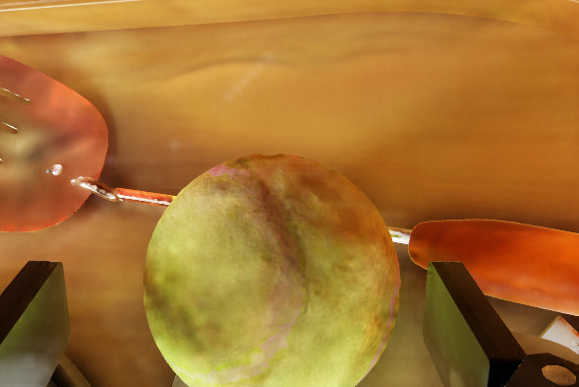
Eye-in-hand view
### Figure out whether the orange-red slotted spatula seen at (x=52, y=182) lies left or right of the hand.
Left.

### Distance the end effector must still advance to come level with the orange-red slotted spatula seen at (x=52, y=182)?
57 mm.

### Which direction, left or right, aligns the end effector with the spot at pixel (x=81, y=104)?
Left.

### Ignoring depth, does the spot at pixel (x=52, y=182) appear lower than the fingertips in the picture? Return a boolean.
False.

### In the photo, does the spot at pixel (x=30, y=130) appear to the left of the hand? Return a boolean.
True

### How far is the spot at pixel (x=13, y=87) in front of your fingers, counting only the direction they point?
84 mm.

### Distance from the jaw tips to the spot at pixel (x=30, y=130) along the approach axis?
71 mm.

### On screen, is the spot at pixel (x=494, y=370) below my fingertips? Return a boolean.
True.

